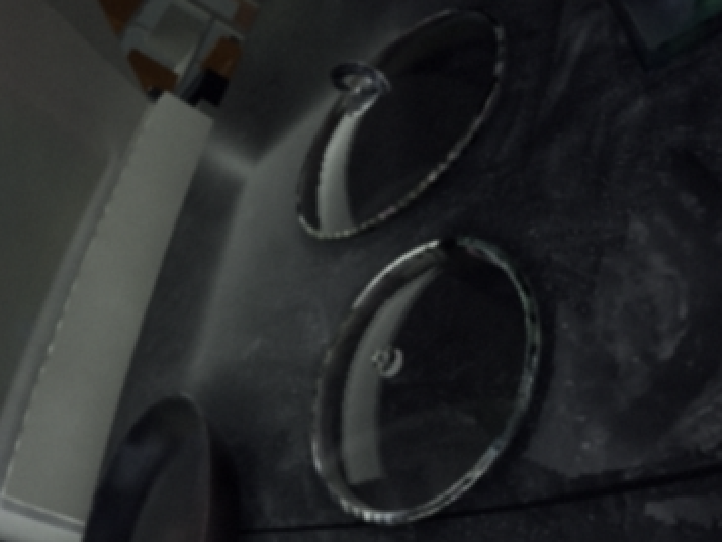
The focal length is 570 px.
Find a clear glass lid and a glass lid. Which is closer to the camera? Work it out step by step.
Clear glass lid: at (464, 375), depth ≈ 25.8 cm
Glass lid: at (447, 71), depth ≈ 37.0 cm
Compare the depths: 25.8 < 37.0
Closer to the camera: clear glass lid
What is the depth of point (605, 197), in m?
0.252
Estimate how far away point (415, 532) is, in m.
0.271
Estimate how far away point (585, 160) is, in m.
0.271
